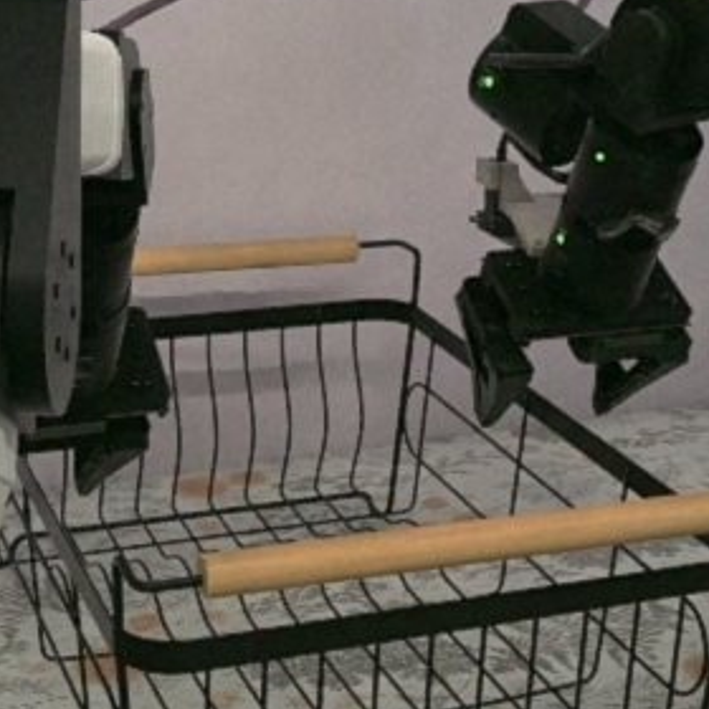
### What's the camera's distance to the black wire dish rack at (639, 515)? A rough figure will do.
74 centimetres

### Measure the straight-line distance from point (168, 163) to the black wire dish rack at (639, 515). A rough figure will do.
54 centimetres

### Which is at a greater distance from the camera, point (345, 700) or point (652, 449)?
point (652, 449)

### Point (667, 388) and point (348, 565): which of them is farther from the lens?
point (667, 388)

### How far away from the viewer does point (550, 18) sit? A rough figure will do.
88 centimetres

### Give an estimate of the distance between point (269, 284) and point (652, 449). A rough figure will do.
34 centimetres

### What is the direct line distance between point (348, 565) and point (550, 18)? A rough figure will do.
33 centimetres

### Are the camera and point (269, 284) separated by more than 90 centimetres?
yes

